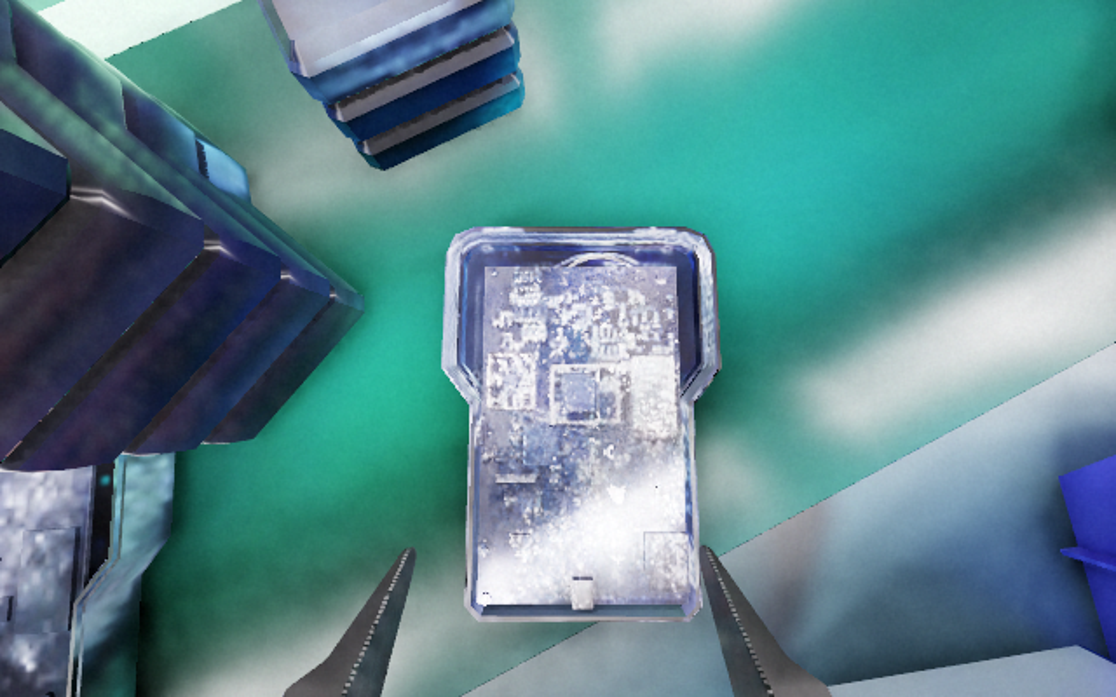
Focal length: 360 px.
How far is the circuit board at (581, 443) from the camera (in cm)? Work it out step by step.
Real span ≈ 14.8 cm
Endpoints: (581, 226), (581, 622)
Span in pixels = 622 - 226 = 396 px
Depth = focal length · real span / span in pixels = 360 · 14.8 / 396 = 13.5 cm
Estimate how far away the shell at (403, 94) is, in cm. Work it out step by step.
Real span ≈ 7.8 cm
Endpoints: (334, 124), (519, 45)
Span in pixels = √((519 - 334)² + (124 - 45)²) = 201 px
Depth = focal length · real span / span in pixels = 360 · 7.8 / 201 = 14.0 cm
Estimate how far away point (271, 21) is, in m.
0.116
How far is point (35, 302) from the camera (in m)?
0.069
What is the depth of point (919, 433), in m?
0.153
